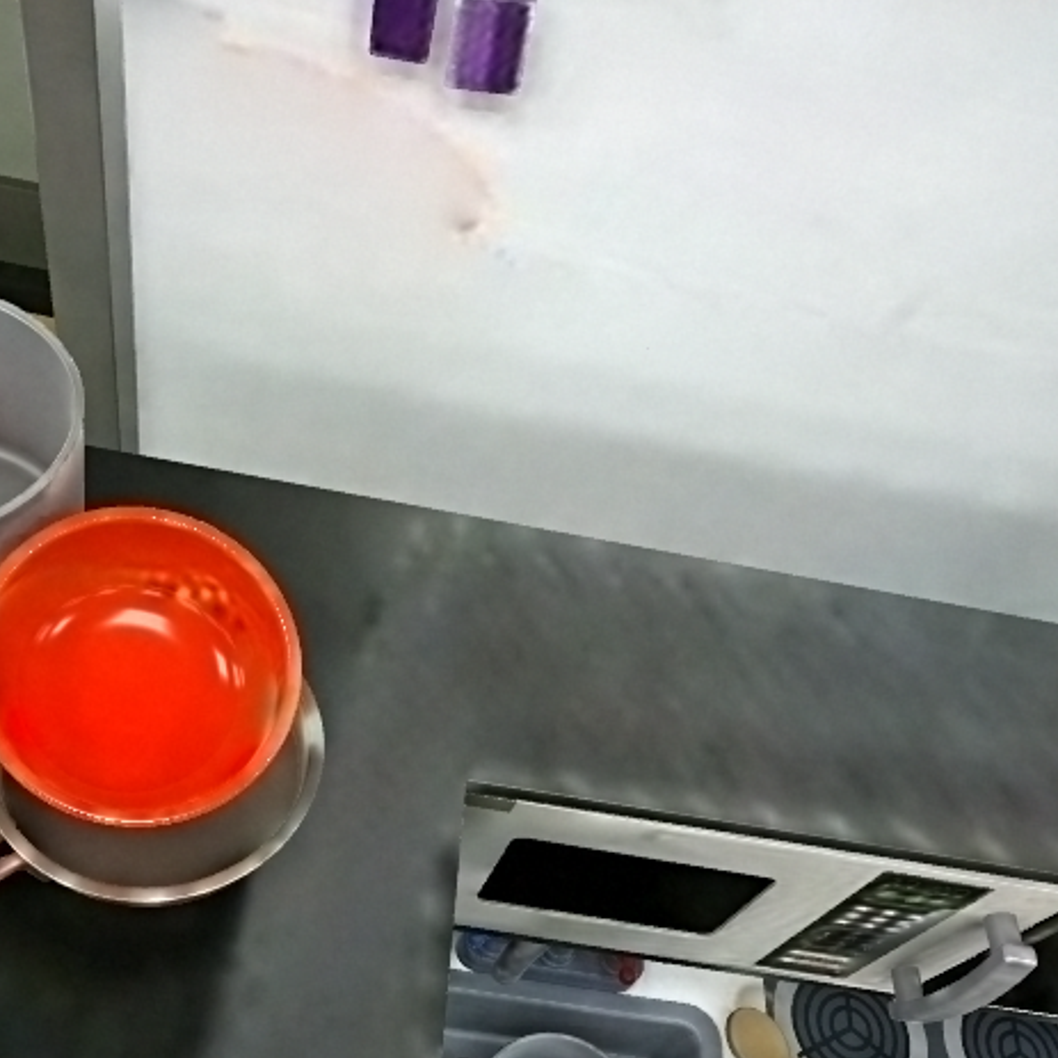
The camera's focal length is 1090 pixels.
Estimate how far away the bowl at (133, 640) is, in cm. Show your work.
Actual size ≈ 11.4 cm
Edges: (133, 507), (133, 826)
Size in the image = 826 - 507 = 319 px
Depth = focal length * actual size / size in the image = 1090 * 11.4 / 319 = 39.0 cm
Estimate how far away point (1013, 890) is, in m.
0.470
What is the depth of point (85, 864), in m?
0.389
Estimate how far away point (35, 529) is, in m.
0.391
